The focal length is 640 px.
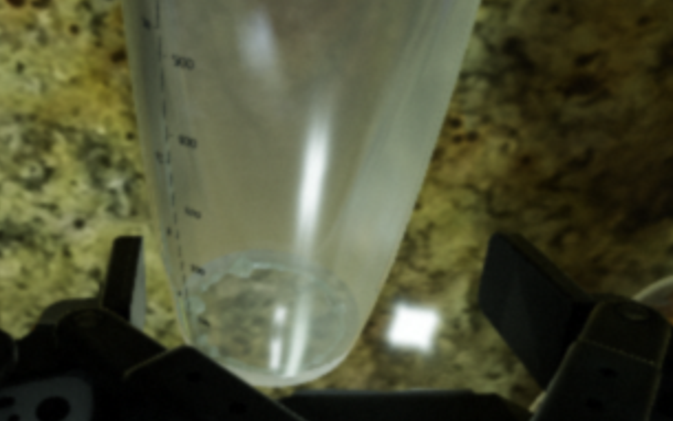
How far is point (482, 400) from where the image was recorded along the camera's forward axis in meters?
0.105

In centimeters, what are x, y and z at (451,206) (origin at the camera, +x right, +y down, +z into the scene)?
(4.3, -0.1, 26.8)

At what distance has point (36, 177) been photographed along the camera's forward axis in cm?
24.0

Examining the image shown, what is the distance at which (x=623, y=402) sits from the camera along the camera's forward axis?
0.097 m

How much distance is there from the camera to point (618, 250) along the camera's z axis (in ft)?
0.945

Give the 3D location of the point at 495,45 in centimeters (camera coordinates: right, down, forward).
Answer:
(5.1, -5.6, 23.6)

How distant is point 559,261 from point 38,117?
21.9cm

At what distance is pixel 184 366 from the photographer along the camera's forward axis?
0.301 ft

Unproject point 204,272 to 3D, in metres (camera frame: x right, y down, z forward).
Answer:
(-0.038, 0.018, 0.177)

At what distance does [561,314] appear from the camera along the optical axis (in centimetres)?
13.8

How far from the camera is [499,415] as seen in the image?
101 mm

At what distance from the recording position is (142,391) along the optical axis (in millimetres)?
89

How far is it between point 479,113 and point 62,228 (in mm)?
171

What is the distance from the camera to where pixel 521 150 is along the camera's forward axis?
0.849 feet

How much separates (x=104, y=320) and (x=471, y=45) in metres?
0.170
